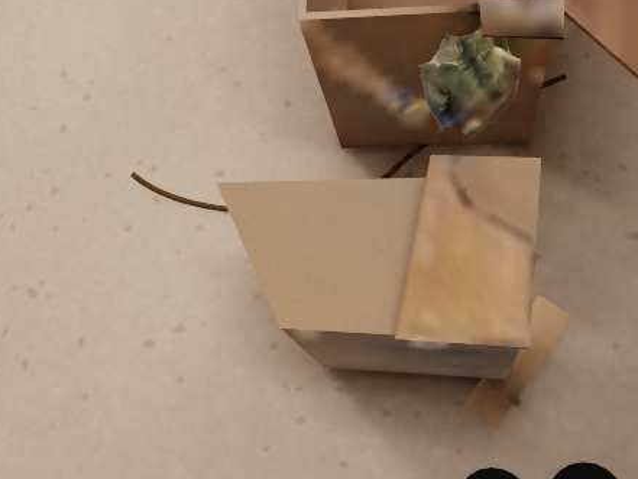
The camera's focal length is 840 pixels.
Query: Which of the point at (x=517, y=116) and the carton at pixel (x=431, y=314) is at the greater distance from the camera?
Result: point at (x=517, y=116)
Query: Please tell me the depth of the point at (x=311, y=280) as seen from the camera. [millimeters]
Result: 725
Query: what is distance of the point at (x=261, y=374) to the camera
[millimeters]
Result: 965
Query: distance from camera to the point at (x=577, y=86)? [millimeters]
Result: 1001
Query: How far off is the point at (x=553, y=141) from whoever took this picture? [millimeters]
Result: 987
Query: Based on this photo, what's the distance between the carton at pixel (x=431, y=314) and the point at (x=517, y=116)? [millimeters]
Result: 327
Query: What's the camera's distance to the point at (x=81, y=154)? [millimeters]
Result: 1078
